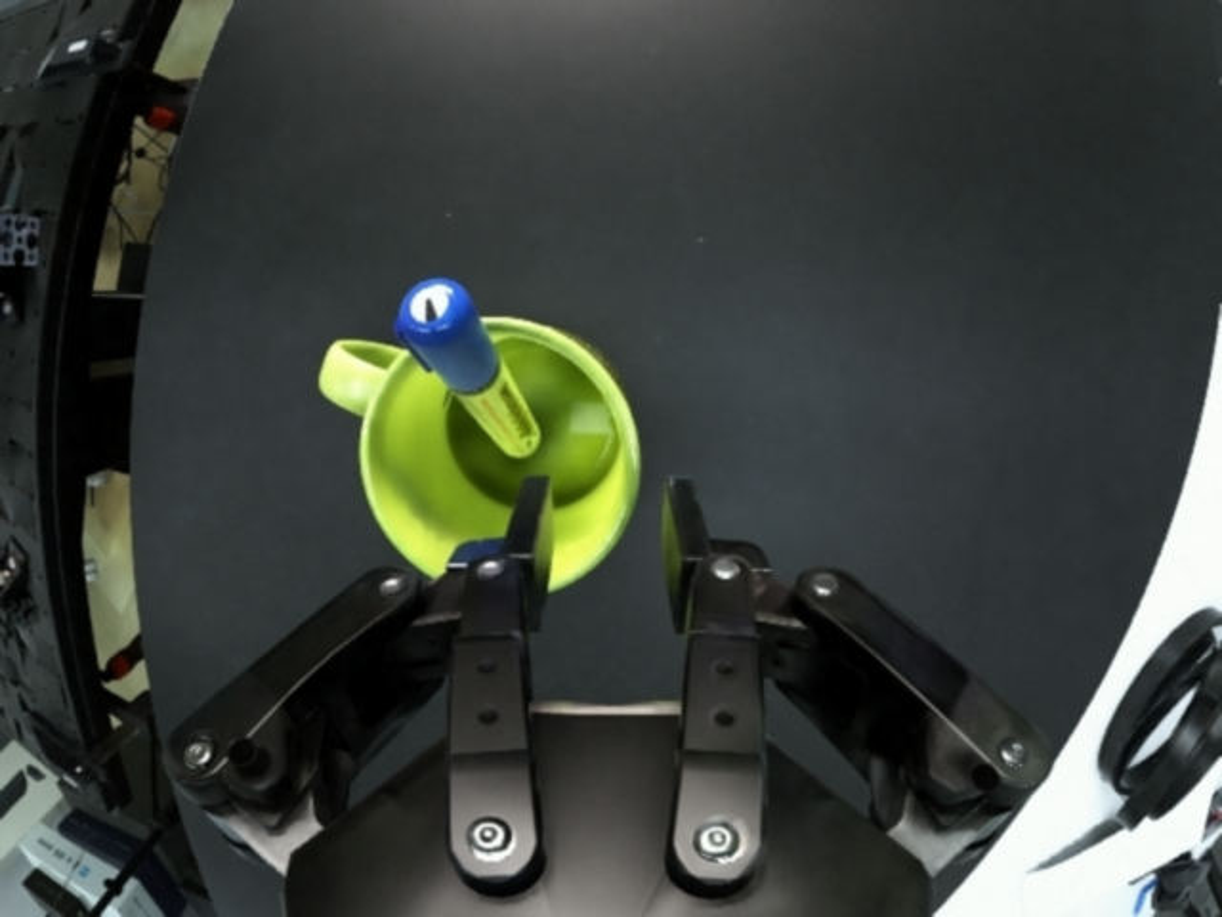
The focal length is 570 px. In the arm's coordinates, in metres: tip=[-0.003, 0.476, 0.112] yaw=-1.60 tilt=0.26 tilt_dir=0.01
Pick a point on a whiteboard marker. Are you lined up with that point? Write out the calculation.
Whiteboard marker: pixel (501, 390)
Spot straight below the gripper: (611, 439)
Gap right in the image ≈ -0.033 m
Gap up in the image ≈ 0.029 m
Image right, in the arm's axes = (cos(yaw), sin(yaw)) = (cos(-1.60), sin(-1.60)) = (-0.029, -1.000)
Image up, in the arm's axes = (-sin(yaw), cos(yaw)) = (1.000, -0.029)
Move = gap right × image right + gap up × image up = -0.033 × (-0.029, -1.000) + 0.029 × (1.000, -0.029) = (0.030, 0.032) m
Goal = tip + move = (-0.003, 0.476) + (0.030, 0.032) = (0.027, 0.508) m
Length of the move = √(0.030² + 0.032²) = 0.044 m
Lined up (within 0.02 m)? 0.044 ≥ 0.02, so no
